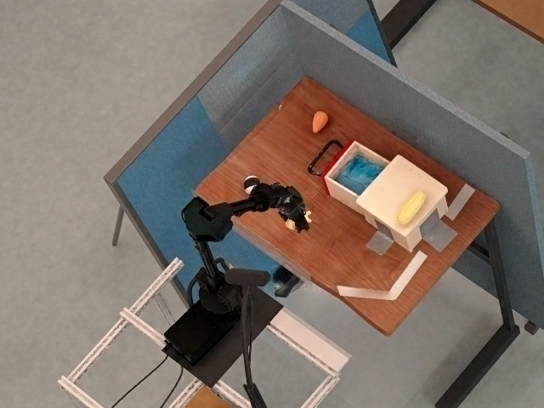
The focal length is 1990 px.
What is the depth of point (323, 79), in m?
4.72
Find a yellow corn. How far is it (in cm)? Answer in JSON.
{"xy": [402, 216], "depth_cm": 439.7}
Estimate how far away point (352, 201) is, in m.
4.54
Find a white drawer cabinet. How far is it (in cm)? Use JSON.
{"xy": [384, 201], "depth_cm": 446.0}
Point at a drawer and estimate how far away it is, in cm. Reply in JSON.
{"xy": [344, 195], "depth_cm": 454.6}
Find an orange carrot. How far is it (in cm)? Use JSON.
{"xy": [322, 119], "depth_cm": 467.9}
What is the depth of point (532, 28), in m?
4.71
